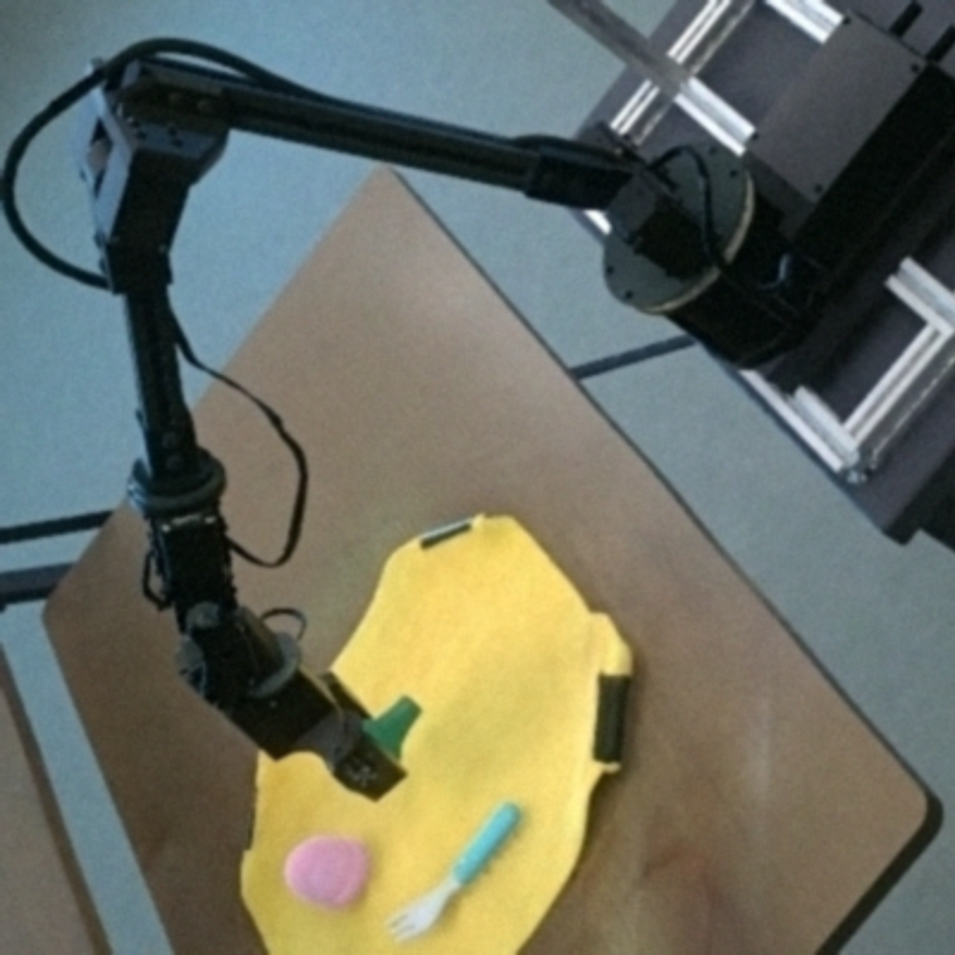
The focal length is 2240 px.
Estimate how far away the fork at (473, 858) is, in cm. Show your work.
Real size ≈ 9.5 cm
Edges: (402, 930), (520, 813)
Size in the image = √((520 − 402)² + (930 − 813)²) = 166 px
Depth = focal length × real size / size in the image = 2240 × 9.5 / 166 = 128.2 cm
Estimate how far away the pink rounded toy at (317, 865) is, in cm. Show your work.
Real size ≈ 4.7 cm
Edges: (289, 854), (364, 883)
Size in the image = √((364 − 289)² + (883 − 854)²) = 80 px
Depth = focal length × real size / size in the image = 2240 × 4.7 / 80 = 131.6 cm
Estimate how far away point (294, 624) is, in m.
1.480
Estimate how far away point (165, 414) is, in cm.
111.4
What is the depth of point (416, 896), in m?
1.280
